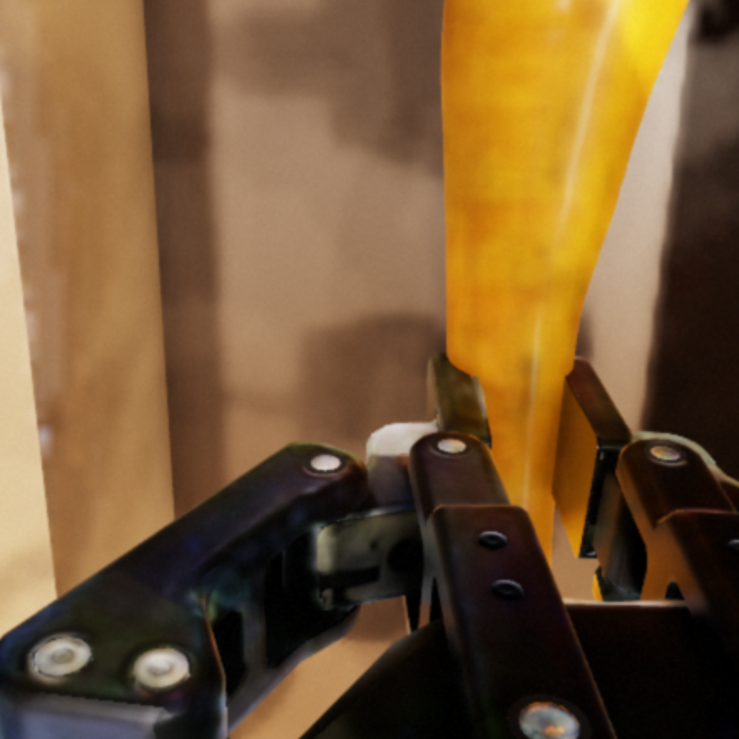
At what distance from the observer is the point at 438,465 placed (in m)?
0.121

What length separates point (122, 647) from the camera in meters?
0.085

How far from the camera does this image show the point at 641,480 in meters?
0.121

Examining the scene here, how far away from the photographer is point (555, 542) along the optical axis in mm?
225

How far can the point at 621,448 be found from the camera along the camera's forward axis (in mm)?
137

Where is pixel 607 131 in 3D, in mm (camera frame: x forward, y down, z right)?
(141, -36, 36)

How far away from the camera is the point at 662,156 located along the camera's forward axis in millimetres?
201

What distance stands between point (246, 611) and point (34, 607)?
49mm

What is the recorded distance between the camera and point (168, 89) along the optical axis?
0.196 metres

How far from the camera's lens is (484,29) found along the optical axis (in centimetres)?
13.8

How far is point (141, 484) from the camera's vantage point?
0.189m

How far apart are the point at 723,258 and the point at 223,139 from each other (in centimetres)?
11.5

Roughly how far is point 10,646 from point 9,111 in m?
0.071

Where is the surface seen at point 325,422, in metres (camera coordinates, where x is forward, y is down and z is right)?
(0.216, 0.013, -0.011)

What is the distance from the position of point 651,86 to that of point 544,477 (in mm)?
67

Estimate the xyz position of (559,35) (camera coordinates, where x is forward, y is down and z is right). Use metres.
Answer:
(0.134, -0.048, 0.027)
